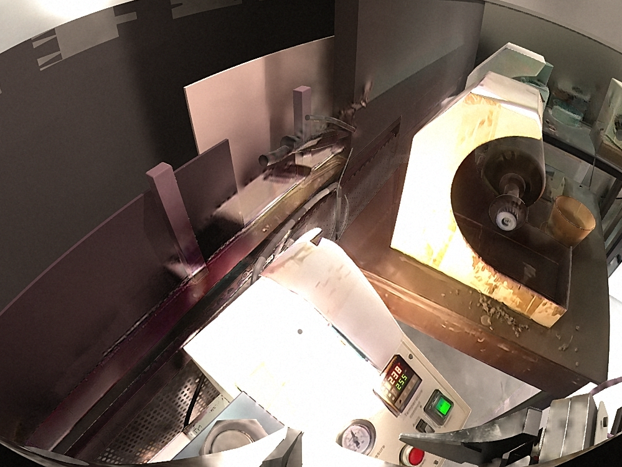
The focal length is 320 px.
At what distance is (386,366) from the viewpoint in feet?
1.06

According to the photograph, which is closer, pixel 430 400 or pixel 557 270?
pixel 430 400

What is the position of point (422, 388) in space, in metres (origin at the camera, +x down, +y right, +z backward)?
(0.179, 0.129, -0.330)

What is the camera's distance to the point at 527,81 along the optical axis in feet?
3.46

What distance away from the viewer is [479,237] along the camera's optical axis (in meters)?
0.63

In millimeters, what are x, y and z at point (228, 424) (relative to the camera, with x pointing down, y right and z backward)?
(68, -29, -99)

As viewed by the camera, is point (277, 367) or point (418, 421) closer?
point (277, 367)

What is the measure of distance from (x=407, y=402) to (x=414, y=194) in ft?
1.09

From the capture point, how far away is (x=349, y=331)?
1.039 feet

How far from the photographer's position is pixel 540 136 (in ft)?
1.08

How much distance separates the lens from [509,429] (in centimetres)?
15.6

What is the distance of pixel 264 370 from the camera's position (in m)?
0.27

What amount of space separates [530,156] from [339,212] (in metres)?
0.41

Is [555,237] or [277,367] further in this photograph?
[555,237]

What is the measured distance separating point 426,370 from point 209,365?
24.5 cm

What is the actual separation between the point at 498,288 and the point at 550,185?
0.51 m

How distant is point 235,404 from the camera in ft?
0.38

